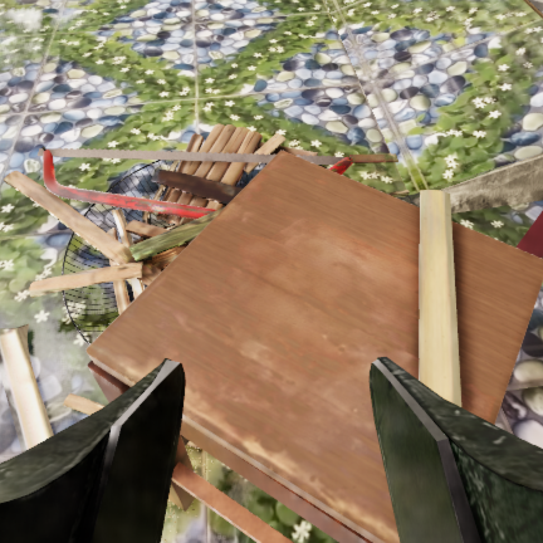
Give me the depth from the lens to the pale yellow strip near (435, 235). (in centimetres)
About 31.9 cm.
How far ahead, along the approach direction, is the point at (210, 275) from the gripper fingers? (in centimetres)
Looks like 13.4 cm.
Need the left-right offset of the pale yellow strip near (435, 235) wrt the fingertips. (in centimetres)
Best guess: 11.2 cm right.
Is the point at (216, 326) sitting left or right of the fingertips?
Left, that's it.
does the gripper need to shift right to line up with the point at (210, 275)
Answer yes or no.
no
